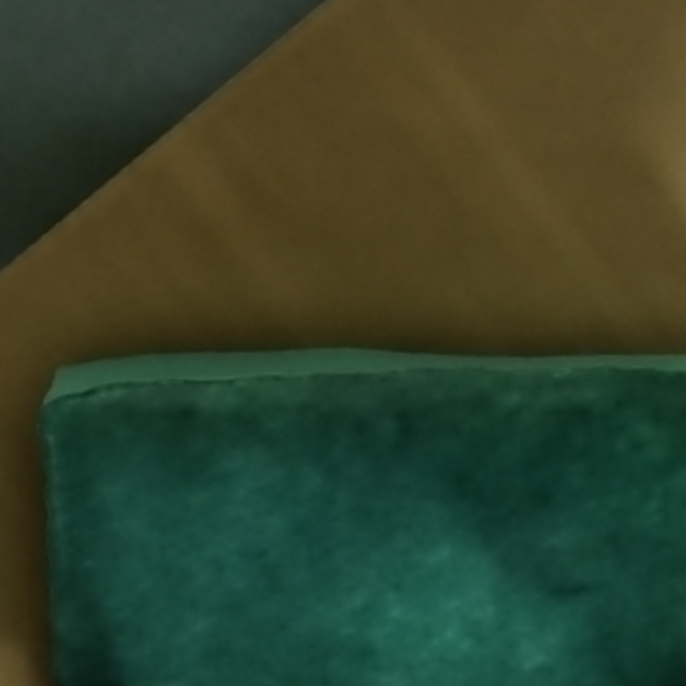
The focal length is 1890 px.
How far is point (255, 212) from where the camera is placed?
17.4 centimetres

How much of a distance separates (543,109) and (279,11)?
0.327m

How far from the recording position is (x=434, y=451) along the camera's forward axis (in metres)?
0.166

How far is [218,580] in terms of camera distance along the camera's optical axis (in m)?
0.170

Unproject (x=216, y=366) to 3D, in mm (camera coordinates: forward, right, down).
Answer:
(171, -11, 2)

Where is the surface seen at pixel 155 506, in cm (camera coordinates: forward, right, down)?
(16.8, -1.7, 1.5)

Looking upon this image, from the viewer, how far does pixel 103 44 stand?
490 millimetres

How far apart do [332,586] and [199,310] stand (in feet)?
0.095

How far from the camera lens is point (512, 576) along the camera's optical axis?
168 millimetres

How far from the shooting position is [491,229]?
17.4 cm

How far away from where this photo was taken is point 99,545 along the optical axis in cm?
16.9

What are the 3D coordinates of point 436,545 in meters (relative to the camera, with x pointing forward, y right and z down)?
(0.168, 0.008, 0.018)

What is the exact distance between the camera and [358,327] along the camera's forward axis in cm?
17.6

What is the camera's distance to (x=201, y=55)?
1.615 feet

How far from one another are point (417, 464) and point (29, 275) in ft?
0.134
